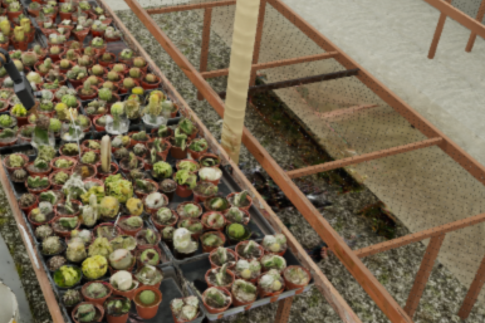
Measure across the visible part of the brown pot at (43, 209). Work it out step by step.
True size ≈ 9.8 cm
Edges: (30, 221), (53, 209)
Apparent size = √((53 - 30)² + (221 - 209)²) = 26 px
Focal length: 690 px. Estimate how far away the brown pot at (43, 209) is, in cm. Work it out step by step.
Distance = focal length · true size / apparent size = 690 · 9.8 / 26 = 260.1 cm
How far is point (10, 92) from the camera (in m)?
3.21
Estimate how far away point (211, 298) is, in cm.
230.1
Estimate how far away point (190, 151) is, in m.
2.94
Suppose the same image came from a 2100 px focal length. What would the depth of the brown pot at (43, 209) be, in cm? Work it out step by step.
Distance = focal length · true size / apparent size = 2100 · 9.8 / 26 = 791.5 cm
